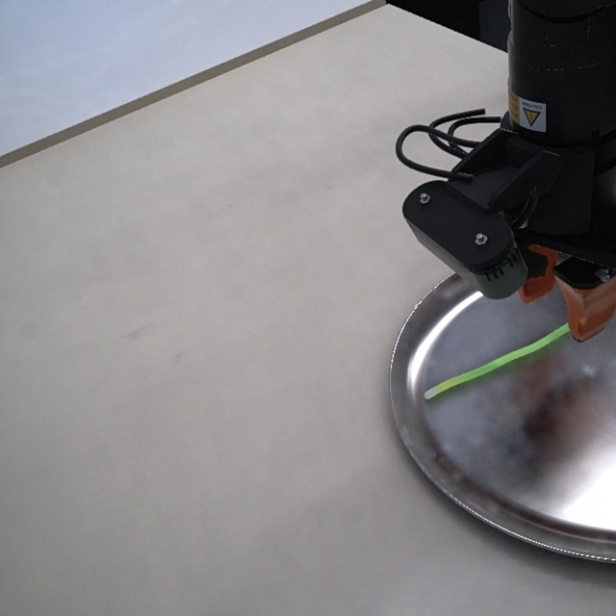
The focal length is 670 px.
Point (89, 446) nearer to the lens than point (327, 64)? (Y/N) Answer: Y.
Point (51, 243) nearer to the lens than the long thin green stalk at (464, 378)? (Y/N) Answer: N.
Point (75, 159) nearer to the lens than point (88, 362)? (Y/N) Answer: N.
